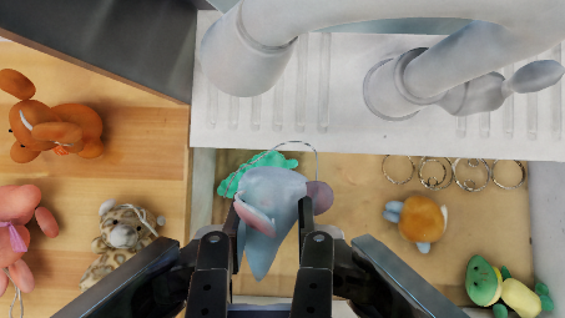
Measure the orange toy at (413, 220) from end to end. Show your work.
Real size ≈ 4.7 cm
Opposite edges: (400, 235), (432, 200)
Size in pixels = √((432 − 400)² + (235 − 200)²) = 47 px
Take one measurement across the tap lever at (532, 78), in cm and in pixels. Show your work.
Real size ≈ 1.7 cm
Opposite edges: (526, 63), (537, 91)
Size in pixels = √((537 − 526)² + (91 − 63)²) = 30 px
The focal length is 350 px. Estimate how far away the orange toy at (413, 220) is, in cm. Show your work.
Distance = focal length × real size / size in pixels = 350 × 4.7 / 47 = 35.0 cm
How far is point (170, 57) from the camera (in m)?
0.240
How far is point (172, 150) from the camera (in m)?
0.284
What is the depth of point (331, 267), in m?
0.122
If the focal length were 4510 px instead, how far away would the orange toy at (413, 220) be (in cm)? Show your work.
Distance = focal length × real size / size in pixels = 4510 × 4.7 / 47 = 451.0 cm
